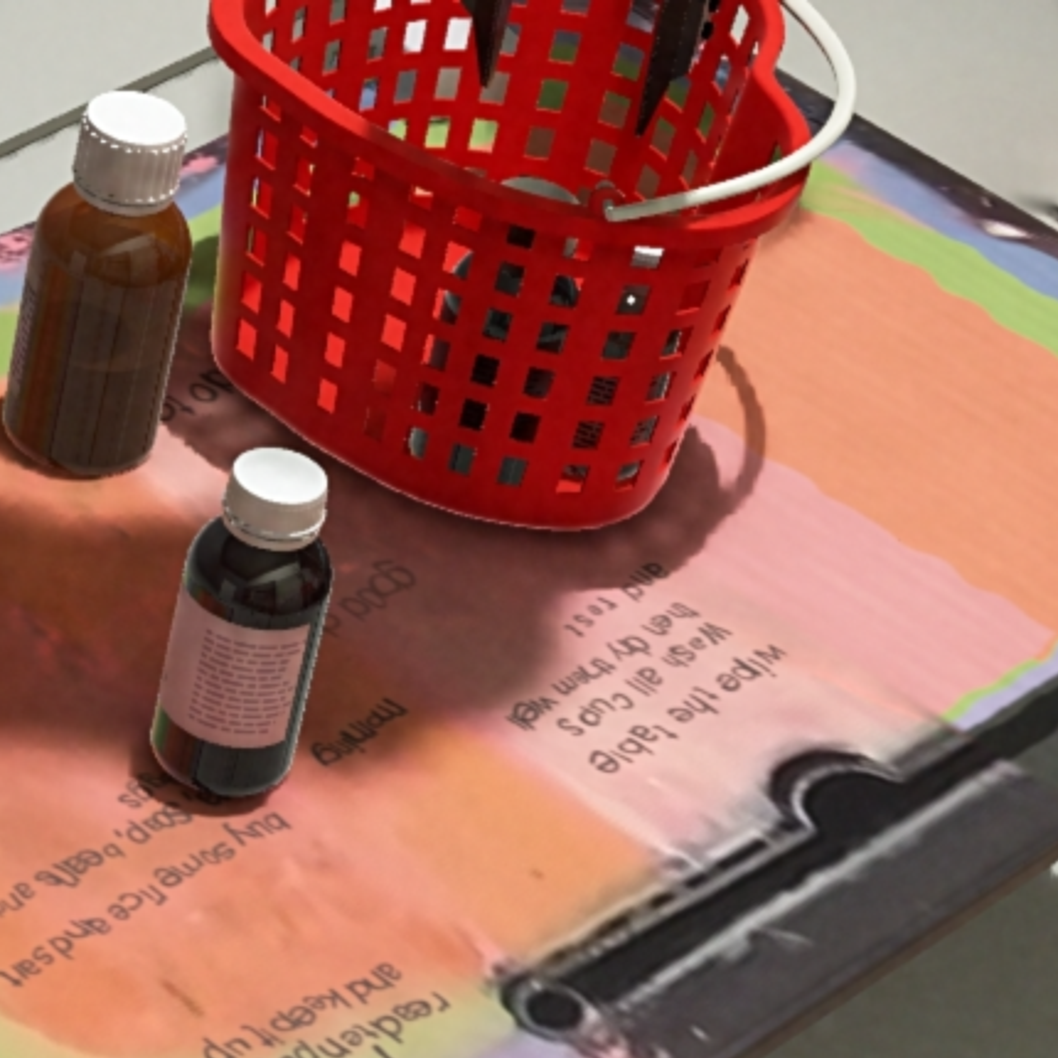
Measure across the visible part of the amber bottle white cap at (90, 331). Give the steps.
Physical size ≈ 4.9 cm
Opposite edges: (17, 317), (174, 347)
Apparent size = √((174 − 17)² + (347 − 317)²) = 160 px
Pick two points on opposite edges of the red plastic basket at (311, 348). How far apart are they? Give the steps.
Physical size ≈ 17.2 cm
Opposite edges: (217, 264), (749, 264)
Apparent size = 749 − 217 = 532 px
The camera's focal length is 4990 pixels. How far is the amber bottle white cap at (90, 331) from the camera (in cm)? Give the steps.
Depth = focal length × physical size ÷ apparent size = 4990 × 4.9 ÷ 160 = 152.8 cm
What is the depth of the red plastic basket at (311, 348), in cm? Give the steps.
Depth = focal length × physical size ÷ apparent size = 4990 × 17.2 ÷ 532 = 161.3 cm
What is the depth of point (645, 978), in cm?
139.9
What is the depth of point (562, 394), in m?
1.524
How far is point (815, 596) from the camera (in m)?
1.564
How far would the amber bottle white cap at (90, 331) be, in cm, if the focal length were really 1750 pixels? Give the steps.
Depth = focal length × physical size ÷ apparent size = 1750 × 4.9 ÷ 160 = 53.6 cm
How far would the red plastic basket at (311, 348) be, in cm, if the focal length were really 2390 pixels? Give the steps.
Depth = focal length × physical size ÷ apparent size = 2390 × 17.2 ÷ 532 = 77.3 cm
